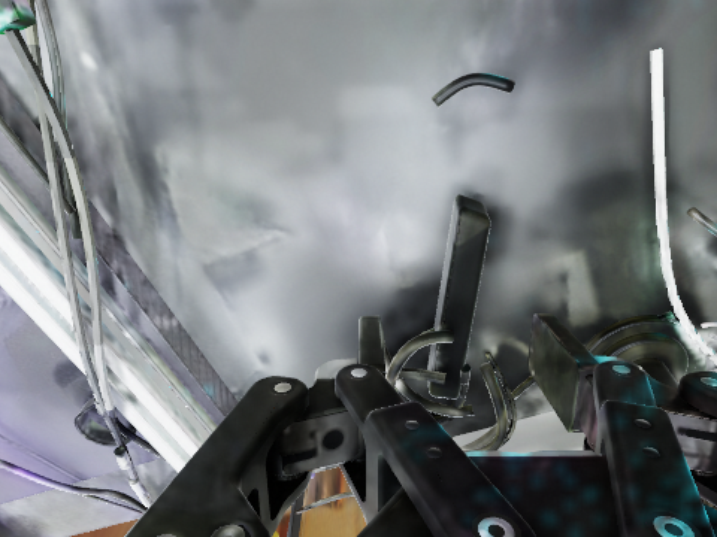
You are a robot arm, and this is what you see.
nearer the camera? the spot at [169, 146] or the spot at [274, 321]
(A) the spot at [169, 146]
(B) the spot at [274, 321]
A
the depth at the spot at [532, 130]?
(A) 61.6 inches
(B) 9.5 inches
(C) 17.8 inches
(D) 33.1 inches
B
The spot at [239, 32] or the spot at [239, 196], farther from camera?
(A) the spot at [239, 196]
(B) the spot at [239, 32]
A
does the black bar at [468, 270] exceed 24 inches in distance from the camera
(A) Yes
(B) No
B
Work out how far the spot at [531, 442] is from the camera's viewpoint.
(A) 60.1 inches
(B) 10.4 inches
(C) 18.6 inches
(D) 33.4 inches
A
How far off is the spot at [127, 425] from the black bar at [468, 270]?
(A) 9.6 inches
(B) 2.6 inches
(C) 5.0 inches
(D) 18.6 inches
A
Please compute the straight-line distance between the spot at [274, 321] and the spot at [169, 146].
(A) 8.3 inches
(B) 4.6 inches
B
